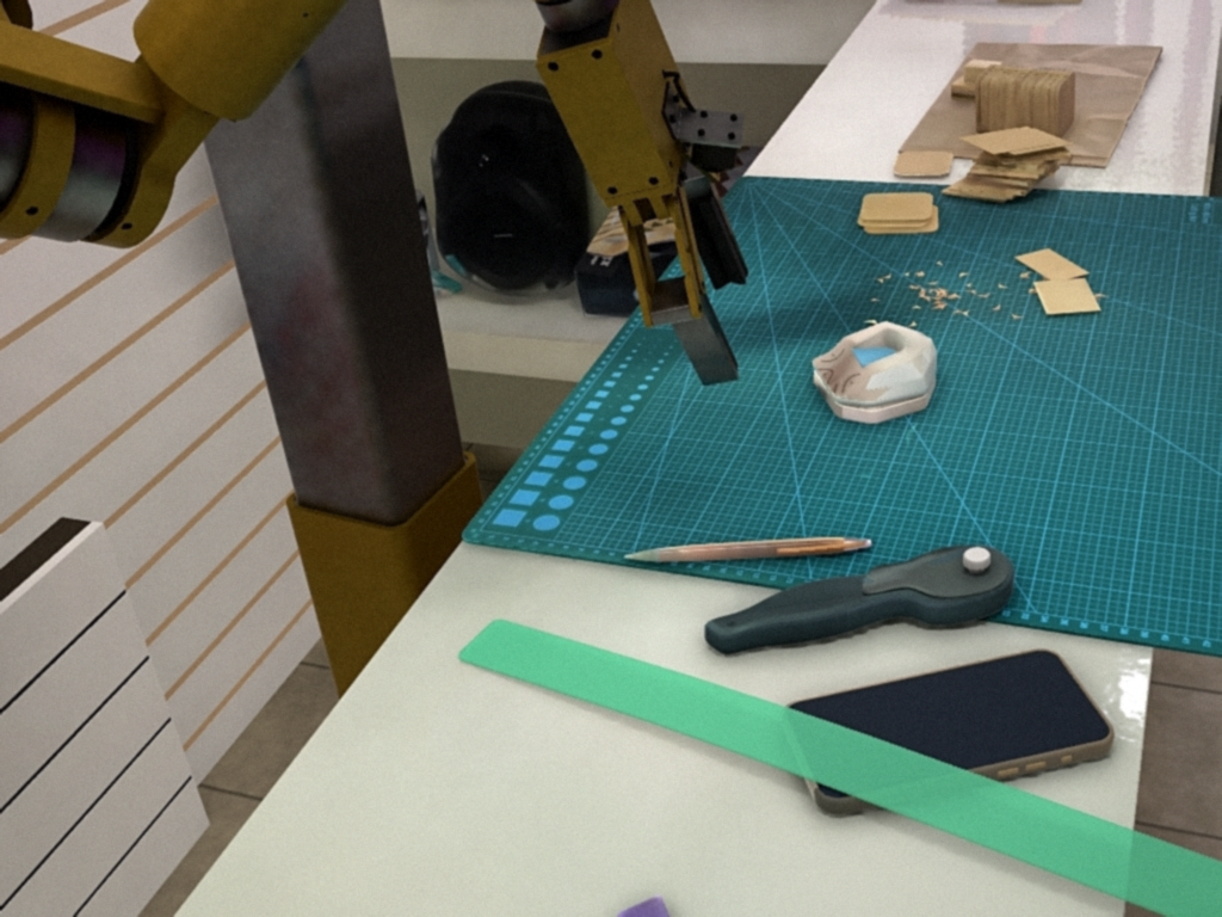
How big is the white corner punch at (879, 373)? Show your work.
True size ≈ 8.1 cm
Opposite edges: (821, 393), (936, 354)
Size in pixels = √((936 − 821)² + (393 − 354)²) = 121 px
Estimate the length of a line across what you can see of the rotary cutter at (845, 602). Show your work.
True size ≈ 16.9 cm
Opposite edges: (704, 626), (1014, 575)
Size in pixels = √((1014 − 704)² + (626 − 575)²) = 314 px
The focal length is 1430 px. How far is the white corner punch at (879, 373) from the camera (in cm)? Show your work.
Distance from the camera = focal length × true size / size in pixels = 1430 × 8.1 / 121 = 95.7 cm
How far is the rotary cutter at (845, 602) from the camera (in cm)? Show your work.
Distance from the camera = focal length × true size / size in pixels = 1430 × 16.9 / 314 = 77.0 cm
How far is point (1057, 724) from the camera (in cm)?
69.2
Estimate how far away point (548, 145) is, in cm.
233.3
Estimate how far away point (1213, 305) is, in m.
1.045
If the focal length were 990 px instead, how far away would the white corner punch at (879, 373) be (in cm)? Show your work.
Distance from the camera = focal length × true size / size in pixels = 990 × 8.1 / 121 = 66.3 cm
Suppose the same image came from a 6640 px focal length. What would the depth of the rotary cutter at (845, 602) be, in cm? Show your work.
Distance from the camera = focal length × true size / size in pixels = 6640 × 16.9 / 314 = 357.4 cm
